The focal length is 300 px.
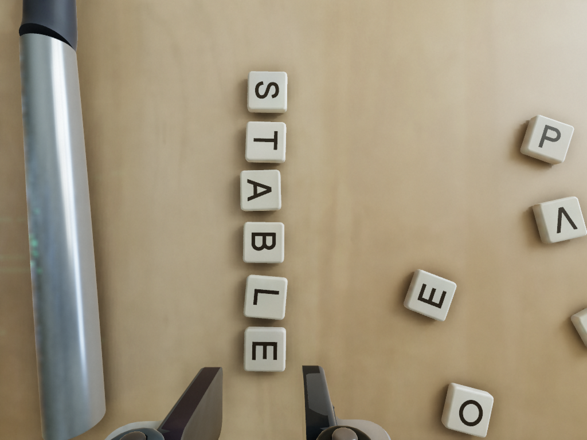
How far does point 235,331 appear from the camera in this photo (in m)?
0.140

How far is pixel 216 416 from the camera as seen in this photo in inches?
3.71

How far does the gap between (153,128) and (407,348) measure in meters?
0.161

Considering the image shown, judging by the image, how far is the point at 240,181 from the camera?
0.139m

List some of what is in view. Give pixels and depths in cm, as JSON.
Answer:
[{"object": "silver rod", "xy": [62, 139], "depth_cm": 11.8}, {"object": "letter tile", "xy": [256, 194], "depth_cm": 13.8}]

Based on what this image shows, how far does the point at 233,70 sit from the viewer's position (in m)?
0.147

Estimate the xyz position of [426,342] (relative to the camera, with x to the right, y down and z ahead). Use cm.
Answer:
(6.2, 5.7, 13.9)

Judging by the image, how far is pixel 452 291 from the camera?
0.135 m

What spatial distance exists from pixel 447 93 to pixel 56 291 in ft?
0.630

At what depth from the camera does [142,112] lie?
146 mm

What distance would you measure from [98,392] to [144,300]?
0.040 metres

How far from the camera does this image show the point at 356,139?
145 millimetres

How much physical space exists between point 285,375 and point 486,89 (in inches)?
6.62

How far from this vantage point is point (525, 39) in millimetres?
147

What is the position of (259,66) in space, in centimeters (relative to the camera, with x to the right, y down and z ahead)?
(-1.7, -7.6, 14.7)

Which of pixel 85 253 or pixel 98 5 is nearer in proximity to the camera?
pixel 85 253
